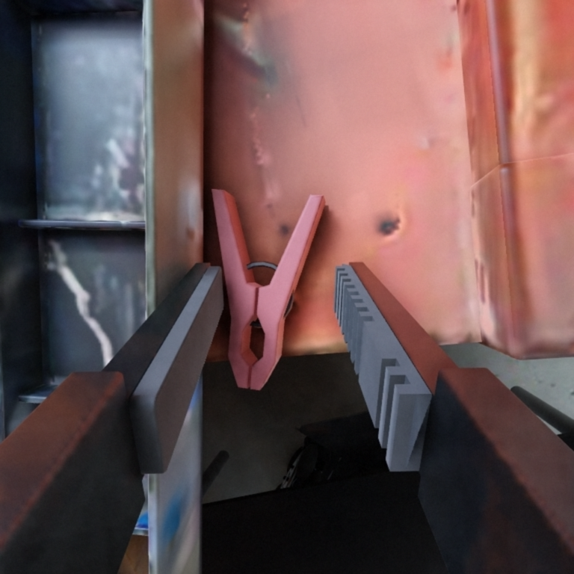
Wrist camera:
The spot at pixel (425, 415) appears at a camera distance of four centimetres.
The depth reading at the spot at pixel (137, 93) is ten centimetres.
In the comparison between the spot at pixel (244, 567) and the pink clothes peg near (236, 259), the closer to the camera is the pink clothes peg near (236, 259).
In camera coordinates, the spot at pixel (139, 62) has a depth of ten centimetres.
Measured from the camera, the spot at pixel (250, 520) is forty-one centimetres away.
